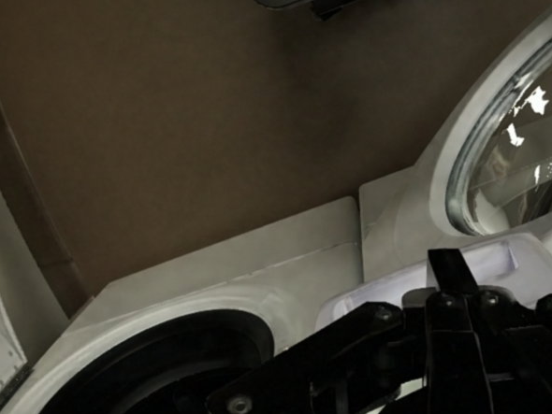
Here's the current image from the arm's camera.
Relative to the gripper, is the surface at (475,266) on the left?
=> No.
How far is the surface at (475,266) in front of your fingers, counting only the gripper's forward direction? A rough figure will do. Tell me briefly.
=> Approx. 9 centimeters.
